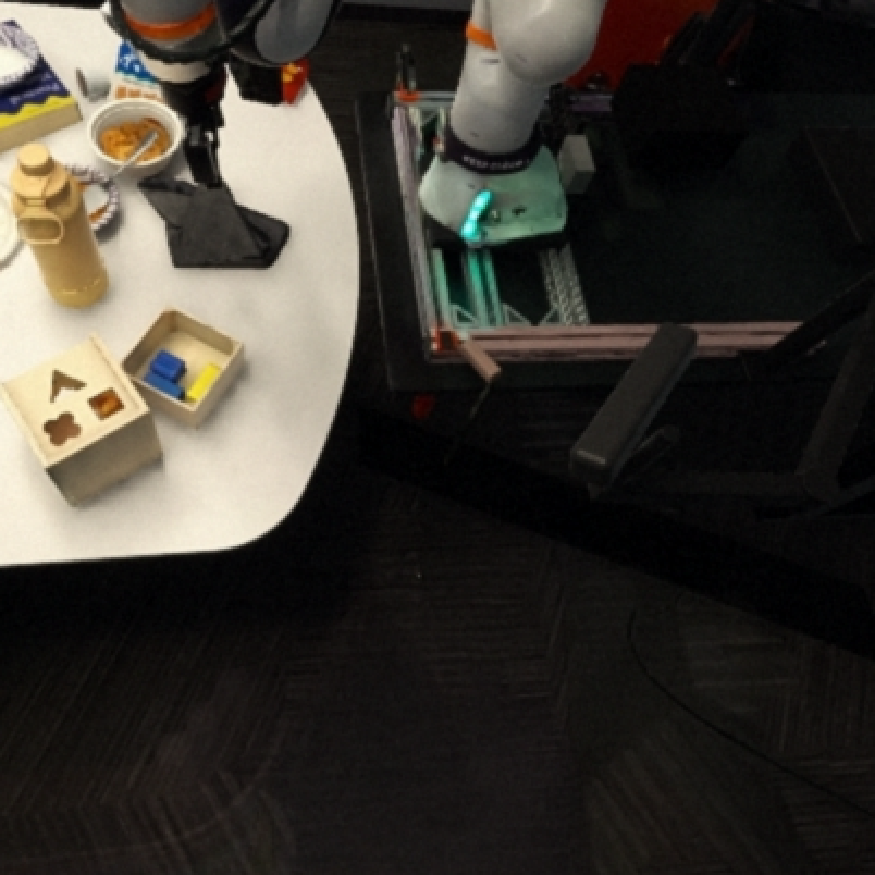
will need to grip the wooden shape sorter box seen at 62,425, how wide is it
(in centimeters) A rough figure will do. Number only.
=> 14
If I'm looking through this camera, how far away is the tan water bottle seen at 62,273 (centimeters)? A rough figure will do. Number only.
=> 103
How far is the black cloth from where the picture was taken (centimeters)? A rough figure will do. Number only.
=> 116
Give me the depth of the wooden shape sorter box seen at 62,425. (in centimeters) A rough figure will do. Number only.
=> 101
